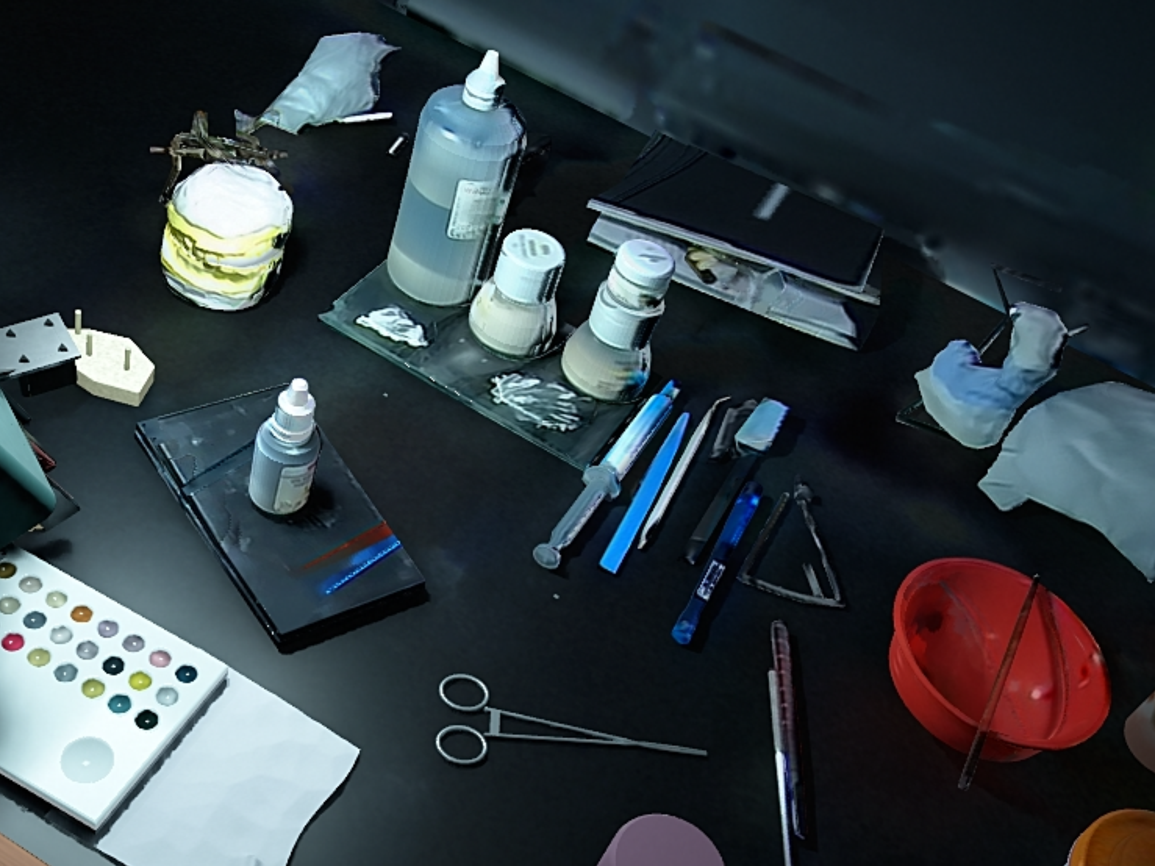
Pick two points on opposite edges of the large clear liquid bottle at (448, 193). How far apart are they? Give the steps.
Real span ≈ 5.8 cm
Edges: (406, 181), (506, 210)
Span in pixels = √((506 - 406)² + (210 - 181)²) = 104 px
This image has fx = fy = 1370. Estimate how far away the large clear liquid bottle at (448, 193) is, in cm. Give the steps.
Distance = focal length × real span / span in pixels = 1370 × 5.8 / 104 = 76.4 cm
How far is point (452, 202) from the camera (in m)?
0.760
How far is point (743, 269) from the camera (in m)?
0.894
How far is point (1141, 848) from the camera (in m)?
0.507
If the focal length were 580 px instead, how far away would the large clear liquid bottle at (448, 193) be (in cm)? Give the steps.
Distance = focal length × real span / span in pixels = 580 × 5.8 / 104 = 32.3 cm
